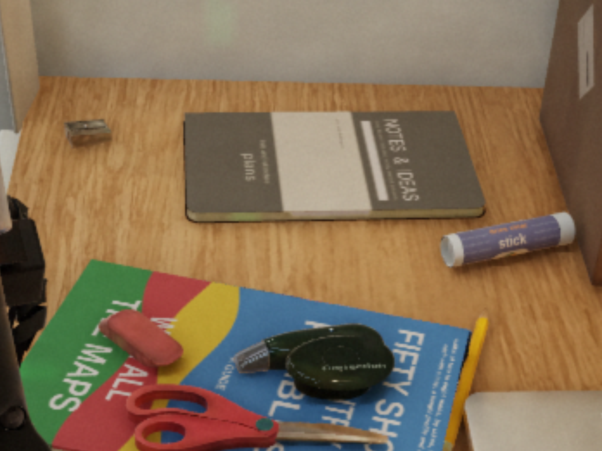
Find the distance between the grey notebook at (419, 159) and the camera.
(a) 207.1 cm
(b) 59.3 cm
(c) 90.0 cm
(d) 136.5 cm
(c)
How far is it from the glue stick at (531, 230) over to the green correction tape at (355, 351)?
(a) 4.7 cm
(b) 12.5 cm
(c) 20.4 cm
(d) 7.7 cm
(c)
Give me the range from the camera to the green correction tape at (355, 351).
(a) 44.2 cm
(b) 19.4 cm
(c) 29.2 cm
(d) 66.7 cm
(d)
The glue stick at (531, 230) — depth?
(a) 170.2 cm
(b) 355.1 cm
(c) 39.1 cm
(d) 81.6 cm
(d)
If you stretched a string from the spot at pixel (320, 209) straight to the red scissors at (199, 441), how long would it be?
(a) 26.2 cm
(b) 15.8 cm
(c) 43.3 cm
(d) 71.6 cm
(a)
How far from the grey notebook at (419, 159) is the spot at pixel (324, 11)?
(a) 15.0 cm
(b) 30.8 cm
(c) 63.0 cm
(a)
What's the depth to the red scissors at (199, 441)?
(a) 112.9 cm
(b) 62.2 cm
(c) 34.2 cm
(b)
